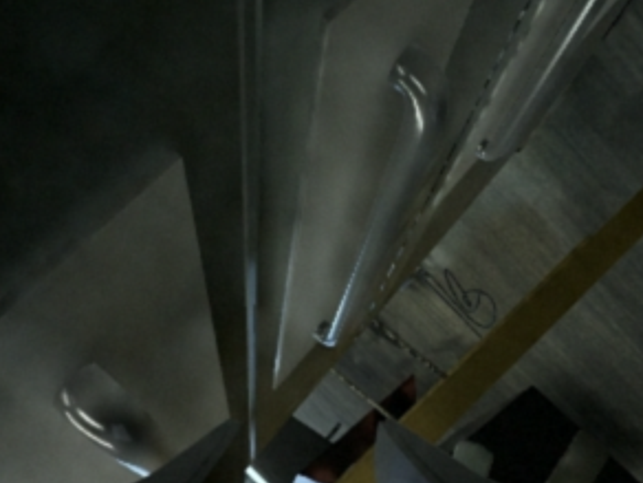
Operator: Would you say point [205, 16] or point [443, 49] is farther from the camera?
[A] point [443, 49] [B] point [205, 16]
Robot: A
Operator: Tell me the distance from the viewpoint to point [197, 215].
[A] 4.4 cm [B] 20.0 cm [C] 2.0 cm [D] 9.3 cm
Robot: D
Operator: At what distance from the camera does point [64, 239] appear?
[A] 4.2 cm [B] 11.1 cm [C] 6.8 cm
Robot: C
